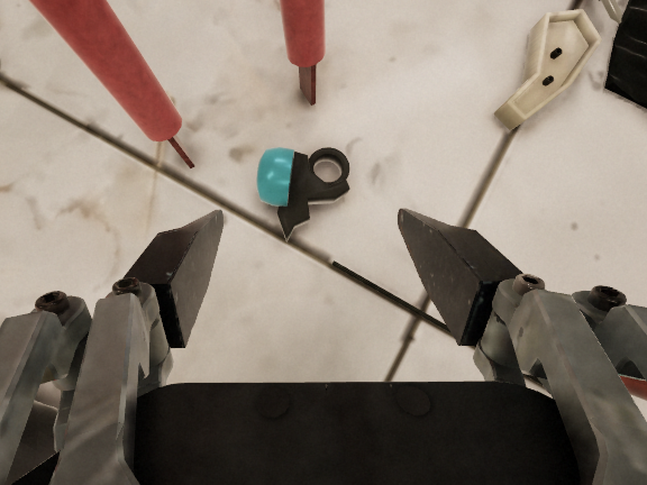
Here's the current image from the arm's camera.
Has point [213, 245] got more than 0.08 m of space between it and the camera?
yes
How far off is point [130, 24] from the teal rounded cap located at [276, 183]? Roughly is fine. Reply in plain English.
Roughly 0.15 m.
Next: the teal rounded cap located at [276, 183] or the thin black rod located at [370, 284], which is closer to the camera? Reply in plain English.
It's the teal rounded cap.
So how far away from us is the cream bracket located at [574, 30] in this picture? Roughly is fine. Reply in plain English.
0.22 m from the camera.
If I drew a straight line from the thin black rod located at [370, 284] to point [602, 192], how long would it be? Roughly is fine. Reply in plain English.
Estimated: 0.16 m.
Find the distance between point [245, 164] and the camera. Roughly is fine. Reply in plain English.
About 0.20 m from the camera.
